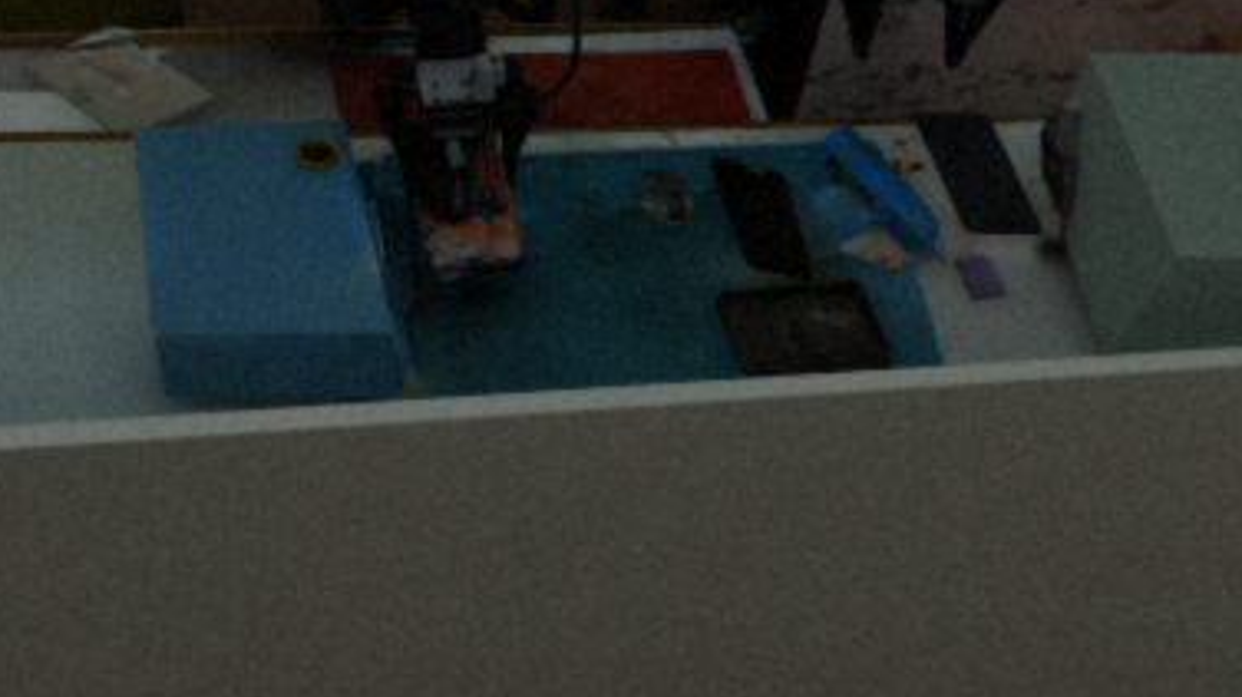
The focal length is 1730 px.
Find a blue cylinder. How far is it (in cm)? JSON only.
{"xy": [883, 203], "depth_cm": 148.0}
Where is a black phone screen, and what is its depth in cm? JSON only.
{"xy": [738, 183], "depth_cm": 149.4}
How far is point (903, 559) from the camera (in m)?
1.206
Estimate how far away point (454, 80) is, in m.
1.269
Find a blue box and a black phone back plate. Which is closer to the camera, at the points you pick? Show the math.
Blue box: at (219, 262), depth ≈ 121.8 cm
Black phone back plate: at (979, 163), depth ≈ 158.3 cm
Compare the depths: 121.8 < 158.3
Answer: blue box
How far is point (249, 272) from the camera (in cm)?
121.7
